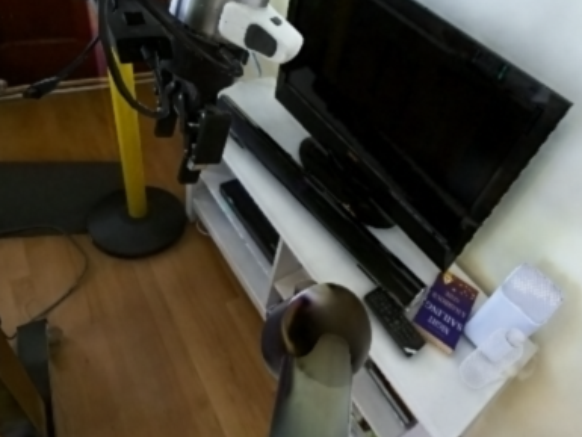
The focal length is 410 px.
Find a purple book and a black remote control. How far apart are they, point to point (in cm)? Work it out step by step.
Purple book: pixel (443, 318), depth ≈ 94.0 cm
Black remote control: pixel (386, 312), depth ≈ 91.3 cm
Gap across the image ≈ 13.7 cm
Depth gap = 94.0 − 91.3 = 2.7 cm
Straight-line distance = √(gap across the image² + depth gap²) = √(13.7² + 2.7²) = 14.0 cm
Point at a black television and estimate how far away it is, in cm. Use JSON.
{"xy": [434, 145], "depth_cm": 92.4}
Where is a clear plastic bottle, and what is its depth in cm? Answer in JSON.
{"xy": [502, 351], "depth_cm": 76.1}
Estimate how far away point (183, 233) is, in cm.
166.4
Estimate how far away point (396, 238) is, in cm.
111.3
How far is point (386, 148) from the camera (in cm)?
104.7
